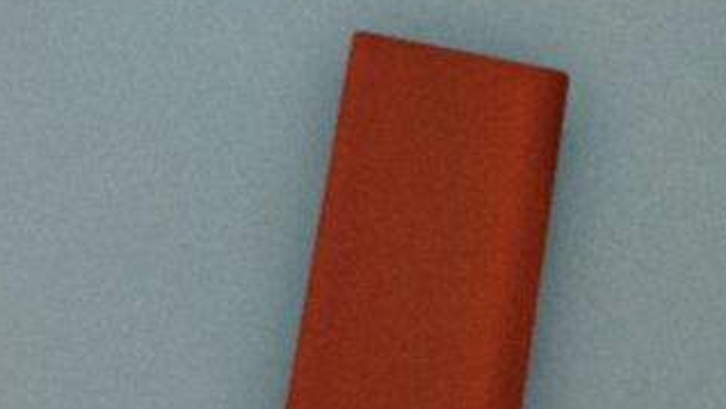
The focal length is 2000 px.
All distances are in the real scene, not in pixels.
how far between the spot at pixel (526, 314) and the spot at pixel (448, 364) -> 12 mm or so.
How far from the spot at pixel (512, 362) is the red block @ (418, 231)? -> I'd say 20 mm.
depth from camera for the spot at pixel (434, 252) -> That's 251 mm.
